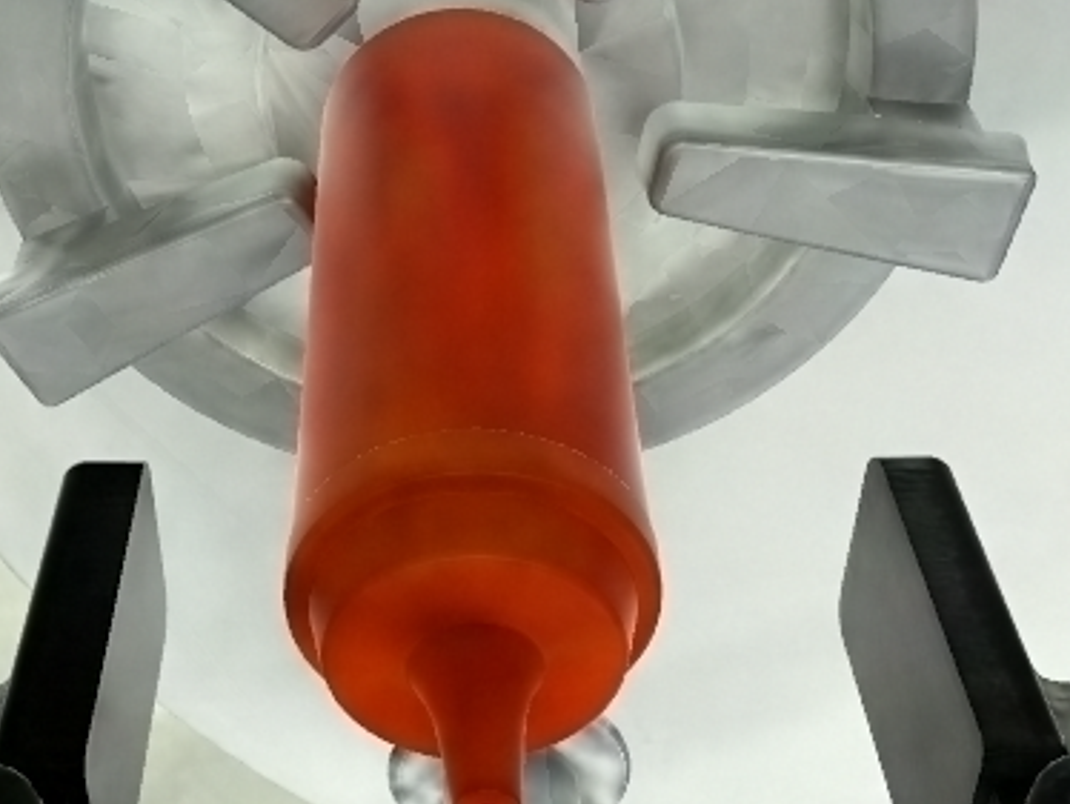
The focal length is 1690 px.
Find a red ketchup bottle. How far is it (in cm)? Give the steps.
Pixel: (496, 221)
Opposite edges: (300, 405), (637, 433)
Size in pixels = √((637 - 300)² + (433 - 405)²) = 338 px
Real size ≈ 3.3 cm
Depth = focal length · real size / size in pixels = 1690 · 3.3 / 338 = 16.5 cm
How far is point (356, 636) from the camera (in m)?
0.147
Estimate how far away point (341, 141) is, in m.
0.200
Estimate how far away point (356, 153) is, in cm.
19.4
